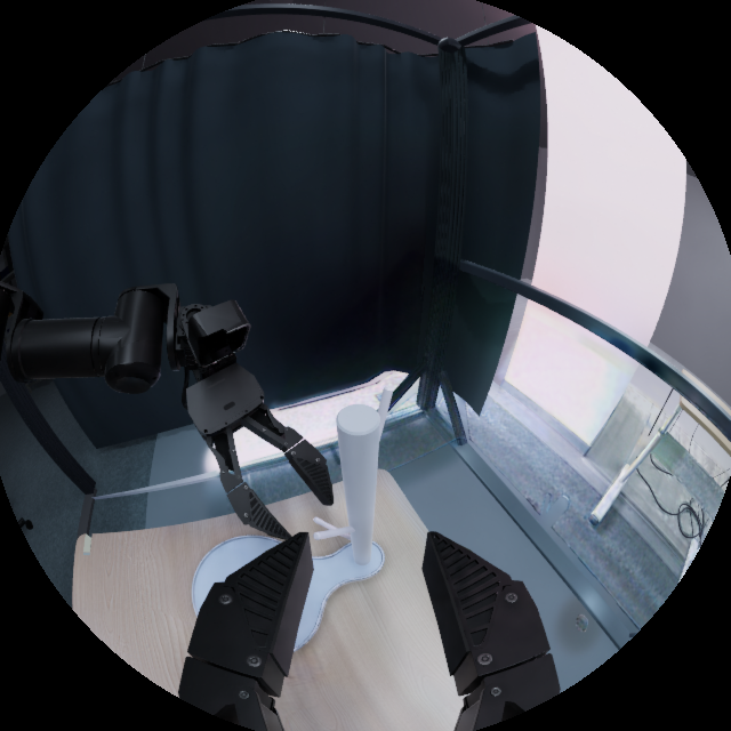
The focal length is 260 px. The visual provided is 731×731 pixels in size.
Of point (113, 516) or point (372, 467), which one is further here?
point (113, 516)

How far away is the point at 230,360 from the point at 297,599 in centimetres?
22.9

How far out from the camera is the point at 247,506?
0.689 feet

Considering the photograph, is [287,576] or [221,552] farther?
[221,552]

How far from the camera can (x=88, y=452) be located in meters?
0.912

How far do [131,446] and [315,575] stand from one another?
152.6cm

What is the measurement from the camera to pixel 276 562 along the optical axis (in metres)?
0.081

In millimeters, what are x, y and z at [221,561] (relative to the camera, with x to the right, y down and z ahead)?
(-184, 250, 234)

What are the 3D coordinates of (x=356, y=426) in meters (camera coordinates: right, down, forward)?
(-0.004, 0.027, 0.114)

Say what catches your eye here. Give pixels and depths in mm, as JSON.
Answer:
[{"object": "white stand", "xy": [367, 563], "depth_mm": 250}]

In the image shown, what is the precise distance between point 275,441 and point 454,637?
0.791 feet

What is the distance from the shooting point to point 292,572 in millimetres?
76

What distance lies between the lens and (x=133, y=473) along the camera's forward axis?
897 millimetres

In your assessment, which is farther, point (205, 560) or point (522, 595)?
point (205, 560)

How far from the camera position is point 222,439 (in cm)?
23.7

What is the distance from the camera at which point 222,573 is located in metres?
0.220

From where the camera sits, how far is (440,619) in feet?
0.215

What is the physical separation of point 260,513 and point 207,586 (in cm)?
16.1
